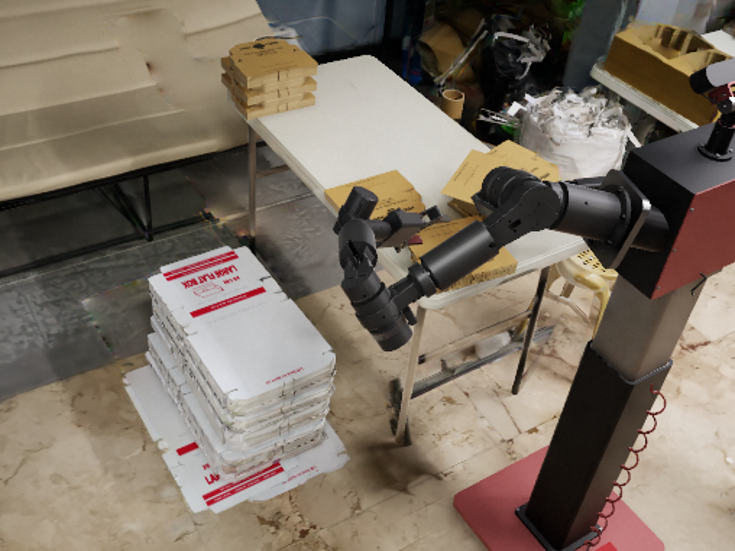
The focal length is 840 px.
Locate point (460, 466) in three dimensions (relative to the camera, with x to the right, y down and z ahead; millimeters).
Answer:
(300, 613, 2683)

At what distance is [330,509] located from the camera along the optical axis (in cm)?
252.3

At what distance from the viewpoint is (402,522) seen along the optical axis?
2.510 metres

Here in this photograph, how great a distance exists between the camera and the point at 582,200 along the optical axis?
60.80 inches

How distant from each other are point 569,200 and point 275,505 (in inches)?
56.79

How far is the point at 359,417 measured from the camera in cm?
280.0

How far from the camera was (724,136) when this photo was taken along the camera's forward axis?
1609mm

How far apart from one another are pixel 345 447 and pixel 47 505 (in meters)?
0.911

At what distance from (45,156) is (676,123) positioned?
7.525 ft

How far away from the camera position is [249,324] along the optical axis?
8.573 ft

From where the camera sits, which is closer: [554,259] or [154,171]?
[554,259]

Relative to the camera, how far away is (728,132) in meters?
1.602

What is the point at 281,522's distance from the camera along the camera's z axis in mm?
2476

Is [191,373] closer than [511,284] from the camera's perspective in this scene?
Yes

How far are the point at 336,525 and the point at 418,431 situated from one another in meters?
0.452

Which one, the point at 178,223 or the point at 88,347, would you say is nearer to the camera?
the point at 88,347

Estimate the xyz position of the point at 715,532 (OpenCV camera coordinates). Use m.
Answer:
(1.073, 0.794, 2.575)
